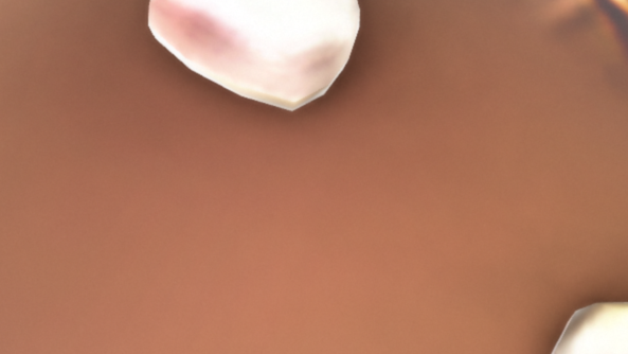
Of the spot at (377, 27) and the spot at (66, 177), which one is farther from the camera?
=> the spot at (377, 27)
Is the camera more than 10 cm away from the spot at (343, 320)?
=> no
Seen from the camera, which is farther off, the spot at (417, 294) or the spot at (92, 47)?
=> the spot at (92, 47)
I'd like the distance from the camera to the spot at (408, 139). (Unit: cm)
=> 9.7 cm
